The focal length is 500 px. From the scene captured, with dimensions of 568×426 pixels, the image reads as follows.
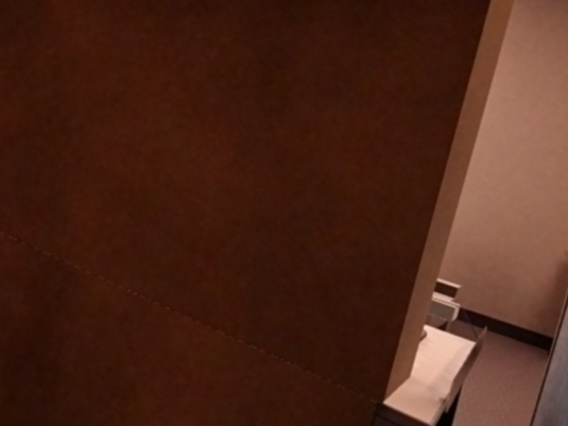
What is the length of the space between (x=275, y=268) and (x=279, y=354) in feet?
0.207

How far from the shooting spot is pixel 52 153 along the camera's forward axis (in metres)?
0.492

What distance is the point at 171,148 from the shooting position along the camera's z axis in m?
0.426

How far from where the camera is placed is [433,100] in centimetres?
33.1

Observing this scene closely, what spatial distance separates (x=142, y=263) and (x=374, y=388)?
8.62 inches

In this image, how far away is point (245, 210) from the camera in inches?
15.37

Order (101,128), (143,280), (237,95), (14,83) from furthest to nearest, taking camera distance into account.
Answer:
(14,83) > (101,128) > (143,280) > (237,95)

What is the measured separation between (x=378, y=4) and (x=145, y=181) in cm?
23.9

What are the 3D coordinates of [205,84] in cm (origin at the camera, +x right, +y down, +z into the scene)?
(-6.6, -10.8, 41.3)

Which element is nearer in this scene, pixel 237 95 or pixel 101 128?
pixel 237 95

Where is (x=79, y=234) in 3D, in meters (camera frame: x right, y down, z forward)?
(-0.196, 0.020, 0.471)

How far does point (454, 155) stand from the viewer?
35.1 centimetres

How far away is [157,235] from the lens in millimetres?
428

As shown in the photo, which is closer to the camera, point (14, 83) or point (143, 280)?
point (143, 280)

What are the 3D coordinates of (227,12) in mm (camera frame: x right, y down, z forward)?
(-46, -166, 406)

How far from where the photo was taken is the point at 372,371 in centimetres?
34.2

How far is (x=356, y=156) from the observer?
1.157ft

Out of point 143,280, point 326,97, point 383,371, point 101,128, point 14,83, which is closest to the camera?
point 383,371

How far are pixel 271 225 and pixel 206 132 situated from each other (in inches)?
3.89

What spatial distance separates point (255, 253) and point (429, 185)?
13.9cm

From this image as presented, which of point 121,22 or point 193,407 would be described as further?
point 121,22

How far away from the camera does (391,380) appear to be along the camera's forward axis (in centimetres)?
34.8

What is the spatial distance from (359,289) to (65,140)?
32.6cm
